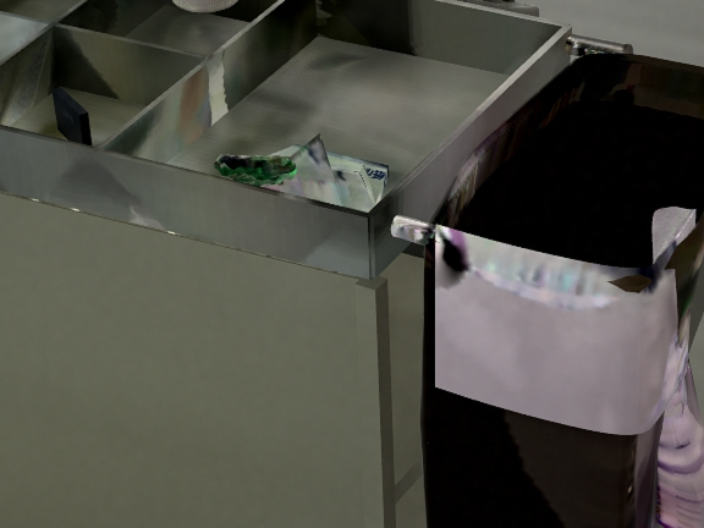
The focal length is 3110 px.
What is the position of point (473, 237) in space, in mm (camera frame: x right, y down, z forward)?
(119, -26, 3049)

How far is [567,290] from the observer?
9.847ft

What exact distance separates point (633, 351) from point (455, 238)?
20.9 cm

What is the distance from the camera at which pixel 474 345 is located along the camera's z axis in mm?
3087

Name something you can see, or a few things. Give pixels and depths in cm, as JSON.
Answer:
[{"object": "green packet", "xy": [276, 169], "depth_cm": 321.1}, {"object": "small dark box", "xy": [71, 122], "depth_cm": 337.8}]

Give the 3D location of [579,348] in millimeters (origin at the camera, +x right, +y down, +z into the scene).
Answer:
(222, 83, 3024)

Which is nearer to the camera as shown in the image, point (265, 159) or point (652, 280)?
point (652, 280)

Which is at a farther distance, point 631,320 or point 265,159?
point 265,159

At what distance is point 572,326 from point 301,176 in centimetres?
37.5

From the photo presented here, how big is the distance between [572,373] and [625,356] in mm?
60

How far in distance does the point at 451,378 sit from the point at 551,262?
0.612 ft

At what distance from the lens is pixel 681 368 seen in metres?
3.107

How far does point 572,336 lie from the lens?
302.2 centimetres

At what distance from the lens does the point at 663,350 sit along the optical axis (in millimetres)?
3037

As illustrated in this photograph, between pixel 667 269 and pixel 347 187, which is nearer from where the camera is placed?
pixel 667 269

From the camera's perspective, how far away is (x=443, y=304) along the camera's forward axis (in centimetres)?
308.9

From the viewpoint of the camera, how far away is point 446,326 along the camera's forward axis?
3.098 m

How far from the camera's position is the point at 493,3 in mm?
4204
